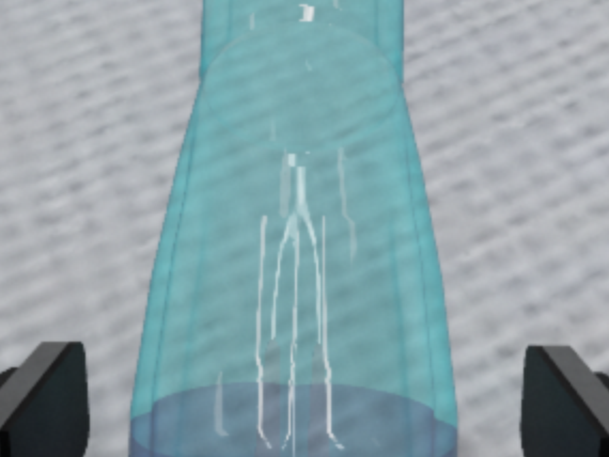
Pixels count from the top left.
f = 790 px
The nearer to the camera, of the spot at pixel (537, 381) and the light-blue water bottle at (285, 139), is the spot at pixel (537, 381).
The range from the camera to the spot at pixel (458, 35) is 0.258 m.
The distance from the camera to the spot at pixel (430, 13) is 0.263 m.
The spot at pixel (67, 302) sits 0.206 m from the camera.
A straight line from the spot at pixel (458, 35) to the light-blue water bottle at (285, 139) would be 0.121 m long.
